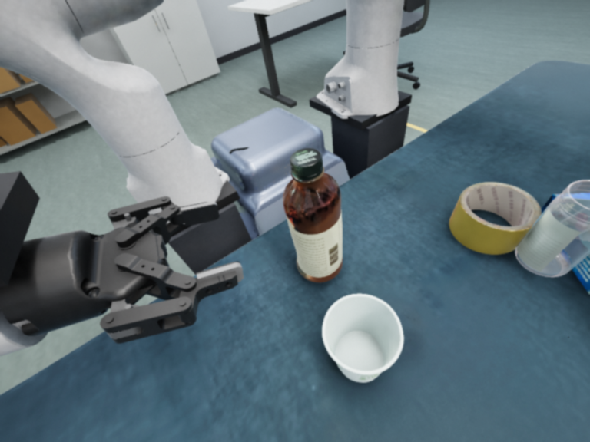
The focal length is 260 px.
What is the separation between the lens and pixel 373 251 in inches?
15.37

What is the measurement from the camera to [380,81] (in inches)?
22.64

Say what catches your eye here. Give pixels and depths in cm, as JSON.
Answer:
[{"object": "yellow tape roll", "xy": [475, 239], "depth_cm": 35.1}, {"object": "brown drink bottle", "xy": [309, 199], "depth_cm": 25.4}, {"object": "clear jar", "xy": [568, 244], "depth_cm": 27.6}, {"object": "white paper cup", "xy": [379, 341], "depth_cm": 29.7}]

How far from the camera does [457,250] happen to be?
0.369 m

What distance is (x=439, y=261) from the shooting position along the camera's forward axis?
0.363 metres

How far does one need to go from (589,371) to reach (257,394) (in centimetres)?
33.9

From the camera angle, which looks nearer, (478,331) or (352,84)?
(478,331)

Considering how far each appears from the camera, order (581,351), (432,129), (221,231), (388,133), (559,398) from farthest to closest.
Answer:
(388,133) > (432,129) > (221,231) > (581,351) > (559,398)

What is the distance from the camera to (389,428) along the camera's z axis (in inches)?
10.04

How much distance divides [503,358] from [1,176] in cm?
47.6

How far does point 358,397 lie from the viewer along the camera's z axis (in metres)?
0.275

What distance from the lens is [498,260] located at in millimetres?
350

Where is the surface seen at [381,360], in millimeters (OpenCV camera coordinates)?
(96, 154, 289)

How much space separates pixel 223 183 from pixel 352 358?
1.282 ft

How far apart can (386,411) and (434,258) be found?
201mm

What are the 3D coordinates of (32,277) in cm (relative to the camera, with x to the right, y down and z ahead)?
(-18.2, 3.9, 18.2)

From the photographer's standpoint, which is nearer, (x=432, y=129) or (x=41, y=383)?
(x=41, y=383)

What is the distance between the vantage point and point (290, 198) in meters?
0.264
